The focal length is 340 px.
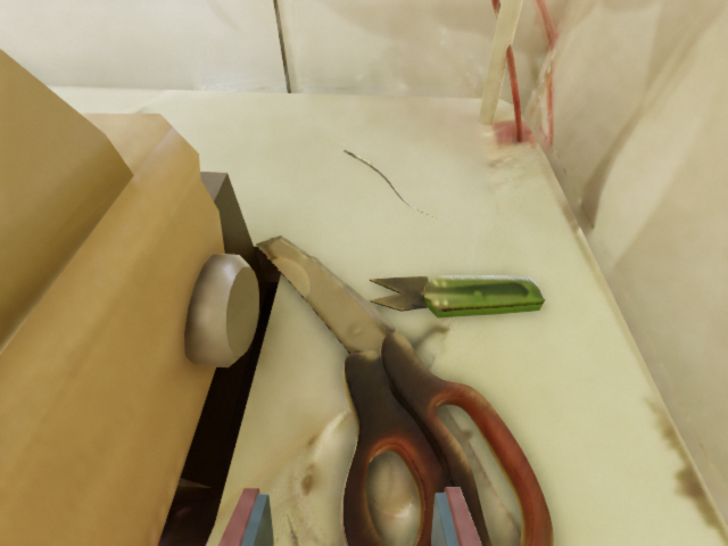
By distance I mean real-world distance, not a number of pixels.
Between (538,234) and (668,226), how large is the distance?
0.242 feet

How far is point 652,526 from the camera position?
5.94 inches

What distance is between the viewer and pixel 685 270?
0.205 meters

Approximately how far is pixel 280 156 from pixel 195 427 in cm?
23.6

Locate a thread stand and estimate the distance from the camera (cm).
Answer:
[502, 38], 27.9 cm

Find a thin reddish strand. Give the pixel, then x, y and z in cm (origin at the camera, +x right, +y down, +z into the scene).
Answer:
[515, 98], at (13.5, -15.6, 30.5)

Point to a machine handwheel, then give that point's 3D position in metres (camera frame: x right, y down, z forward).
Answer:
[217,302], at (-0.065, 0.013, 0.152)

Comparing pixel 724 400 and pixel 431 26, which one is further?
pixel 431 26

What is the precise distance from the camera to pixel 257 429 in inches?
6.82

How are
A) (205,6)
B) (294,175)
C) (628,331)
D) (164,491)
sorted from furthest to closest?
(205,6) > (294,175) > (628,331) > (164,491)

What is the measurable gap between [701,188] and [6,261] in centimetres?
30.4

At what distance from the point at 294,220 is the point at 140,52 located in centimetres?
32.3

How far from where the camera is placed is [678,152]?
21.4 centimetres

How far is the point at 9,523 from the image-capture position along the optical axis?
0.076 meters

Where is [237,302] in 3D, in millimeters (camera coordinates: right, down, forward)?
(-61, 14, 166)

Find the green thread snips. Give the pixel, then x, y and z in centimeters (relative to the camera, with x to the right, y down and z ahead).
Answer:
[453,303], at (5.5, 1.9, 21.1)

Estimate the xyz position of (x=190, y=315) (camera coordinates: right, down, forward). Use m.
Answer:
(-0.075, 0.018, 0.148)

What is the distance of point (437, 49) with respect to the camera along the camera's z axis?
1.290ft

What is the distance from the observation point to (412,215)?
267 mm

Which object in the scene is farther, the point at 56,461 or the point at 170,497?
the point at 170,497

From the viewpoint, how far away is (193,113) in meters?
0.361
